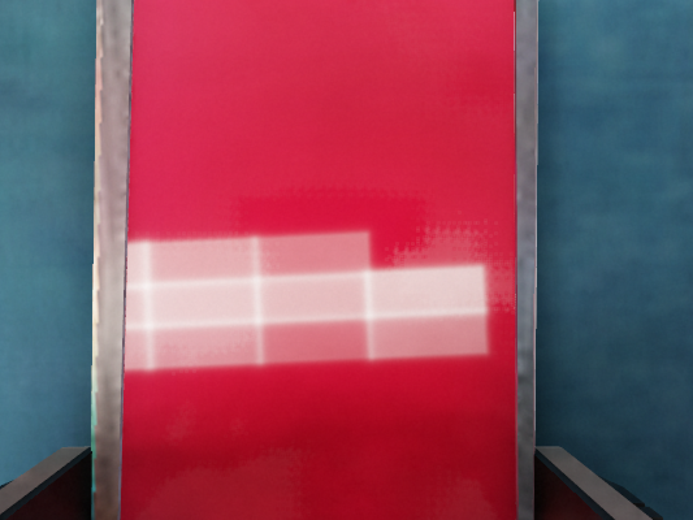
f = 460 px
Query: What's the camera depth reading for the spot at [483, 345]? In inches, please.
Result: about 3.3 inches
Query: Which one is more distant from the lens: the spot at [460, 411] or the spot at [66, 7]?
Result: the spot at [66, 7]
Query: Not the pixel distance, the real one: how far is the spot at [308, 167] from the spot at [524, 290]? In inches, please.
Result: about 1.8 inches
